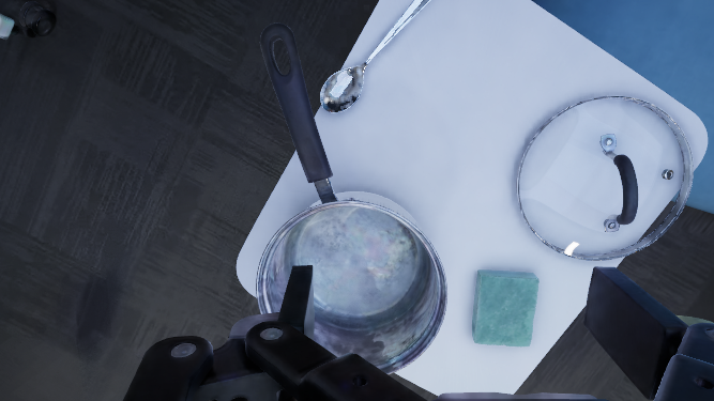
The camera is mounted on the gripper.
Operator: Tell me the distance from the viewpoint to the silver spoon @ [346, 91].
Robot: 49.3 centimeters or so.
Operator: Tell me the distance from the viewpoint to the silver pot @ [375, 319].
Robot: 53.9 centimeters or so.
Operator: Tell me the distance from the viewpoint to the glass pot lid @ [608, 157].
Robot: 46.7 centimeters or so.
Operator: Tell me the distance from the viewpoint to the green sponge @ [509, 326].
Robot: 52.1 centimeters or so.
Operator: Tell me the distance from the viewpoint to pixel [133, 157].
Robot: 116.7 centimeters or so.
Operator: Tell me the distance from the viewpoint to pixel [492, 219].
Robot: 51.5 centimeters or so.
